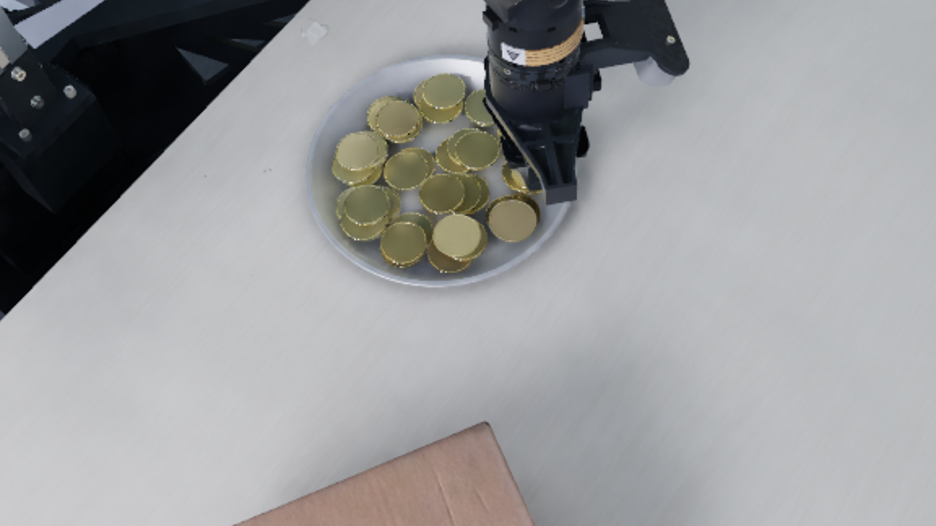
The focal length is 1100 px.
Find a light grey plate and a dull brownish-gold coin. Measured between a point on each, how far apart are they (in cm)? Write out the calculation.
Light grey plate: at (355, 101), depth: about 86.5 cm
Dull brownish-gold coin: at (506, 216), depth: about 79.0 cm
Difference across the image: about 13.7 cm
Depth difference = 86.5 - 79.0 = 7.5 cm
Total distance = sqrt(difference across the image^2 + depth difference^2) = sqrt(13.7^2 + 7.5^2) = 15.6 cm
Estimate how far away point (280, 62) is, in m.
0.915
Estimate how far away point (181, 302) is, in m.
0.810
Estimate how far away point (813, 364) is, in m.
0.707
